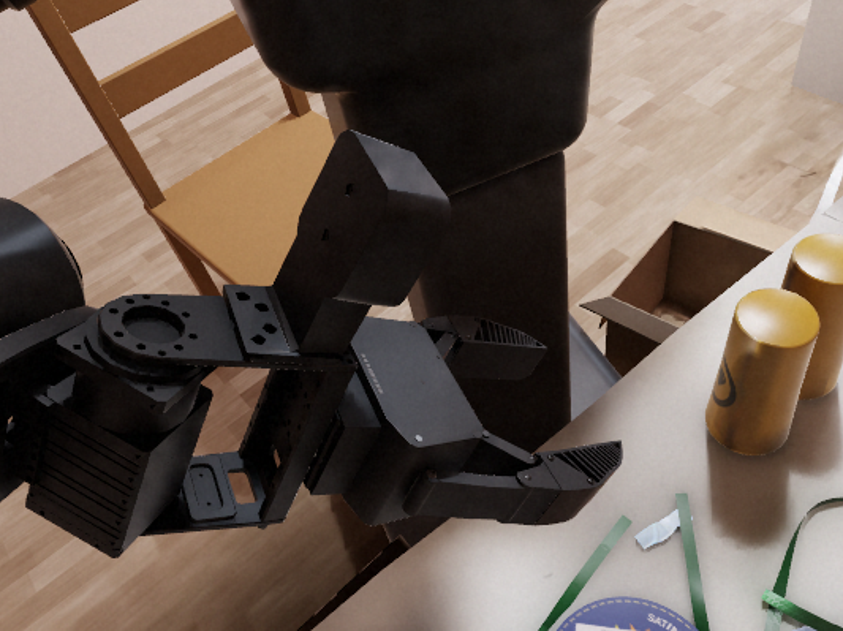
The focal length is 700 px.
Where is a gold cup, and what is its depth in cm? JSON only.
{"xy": [763, 426], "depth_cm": 53.7}
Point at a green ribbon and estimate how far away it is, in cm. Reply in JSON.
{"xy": [813, 620], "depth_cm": 47.6}
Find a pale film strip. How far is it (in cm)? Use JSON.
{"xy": [672, 521], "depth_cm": 54.0}
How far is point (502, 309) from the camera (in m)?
0.797
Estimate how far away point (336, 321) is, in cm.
25.2
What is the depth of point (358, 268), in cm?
23.1
